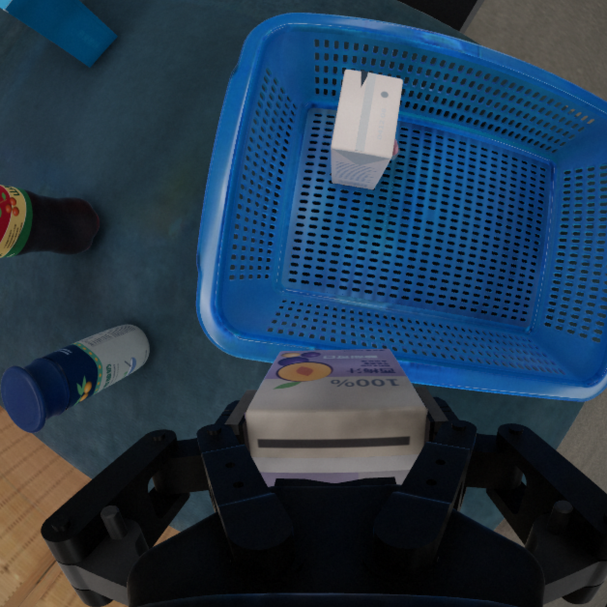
<question>How much do I need to move up or down, in my own frame, to center the gripper on the white carton at (372,103)?</question>
<answer>0.171 meters up</answer>
<question>Still short of the white carton at (372,103) after the jaws advance 0.21 meters straight ahead?</question>
<answer>no</answer>
<question>Does reaching the white carton at (372,103) mean moving the hand left or right?</question>
<answer>right</answer>
